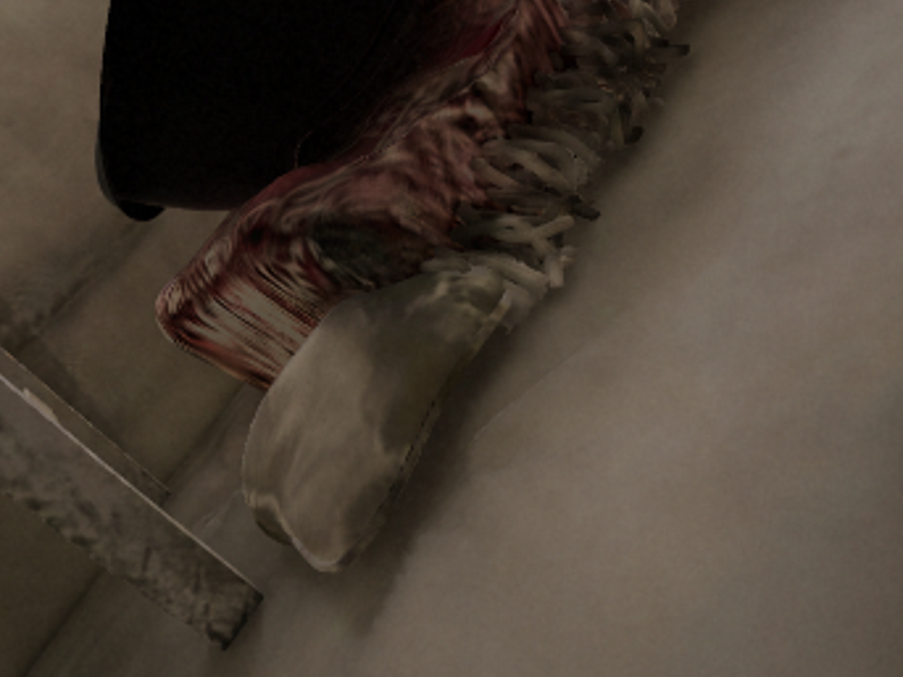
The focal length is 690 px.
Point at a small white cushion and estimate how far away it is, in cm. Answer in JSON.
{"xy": [319, 483], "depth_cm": 25.3}
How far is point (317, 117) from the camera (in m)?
0.389
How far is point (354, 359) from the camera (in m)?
0.274
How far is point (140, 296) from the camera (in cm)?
57.5
